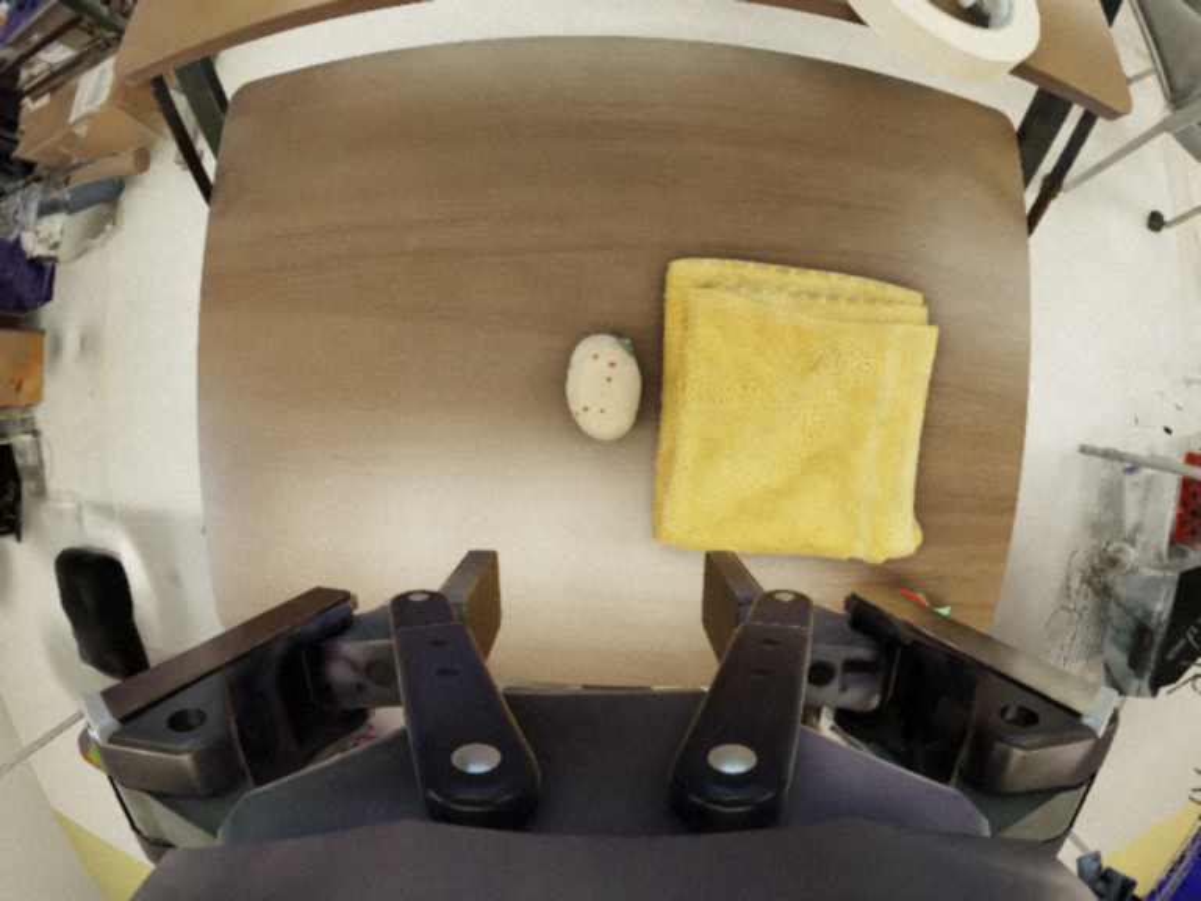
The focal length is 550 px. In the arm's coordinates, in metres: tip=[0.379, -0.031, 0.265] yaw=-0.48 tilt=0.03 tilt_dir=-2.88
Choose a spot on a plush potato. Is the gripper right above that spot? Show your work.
Plush potato: at (596, 384)
Where the gripper would land: (607, 469)
Error right in the picture ≈ -0.005 m
Error up in the picture ≈ 0.053 m
Picture right, in the arm's axes = (cos(yaw), sin(yaw)) = (cos(-0.48), sin(-0.48)) = (0.887, -0.462)
Picture up, in the arm's axes = (-sin(yaw), cos(yaw)) = (0.462, 0.887)
Move = error right · picture right + error up · picture up = -0.005 · (0.887, -0.462) + 0.053 · (0.462, 0.887) = (0.020, 0.049) m
Goal = tip + move = (0.379, -0.031) + (0.020, 0.049) = (0.399, 0.018) m
Distance to move = √(0.020² + 0.049²) = 0.053 m
Lined up (within 0.02 m)? 0.053 ≥ 0.02, so no
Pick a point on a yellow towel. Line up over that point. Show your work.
Yellow towel: at (754, 344)
Where the gripper would land: (607, 469)
Error right in the picture ≈ 0.086 m
Error up in the picture ≈ 0.076 m
Picture right, in the arm's axes = (cos(yaw), sin(yaw)) = (cos(-0.48), sin(-0.48)) = (0.887, -0.462)
Picture up, in the arm's axes = (-sin(yaw), cos(yaw)) = (0.462, 0.887)
Move = error right · picture right + error up · picture up = 0.086 · (0.887, -0.462) + 0.076 · (0.462, 0.887) = (0.111, 0.028) m
Goal = tip + move = (0.379, -0.031) + (0.111, 0.028) = (0.490, -0.003) m
Distance to move = √(0.111² + 0.028²) = 0.114 m
Lined up before the move (within 0.02 m)? 0.114 ≥ 0.02, so no
